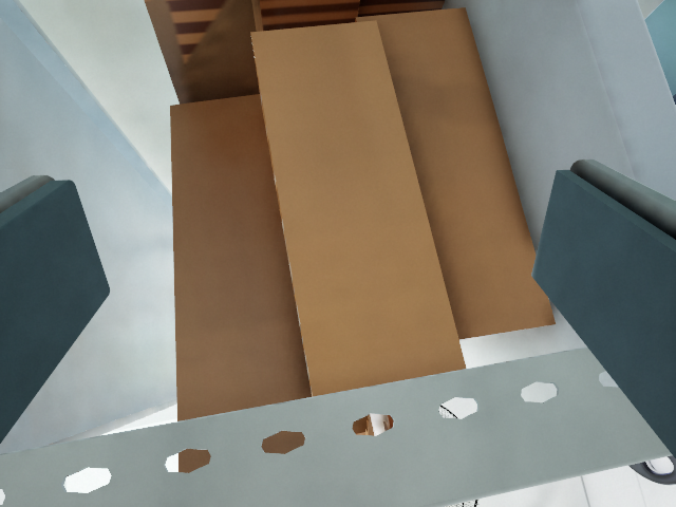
Which is nearer in depth, the brown cardboard box near 349,262 or pixel 57,94?
the brown cardboard box near 349,262

Estimate the distance between the camera and pixel 284,266. Round it.
22 cm

Give the depth of pixel 352,125 relative to the camera. Round it.
21 cm

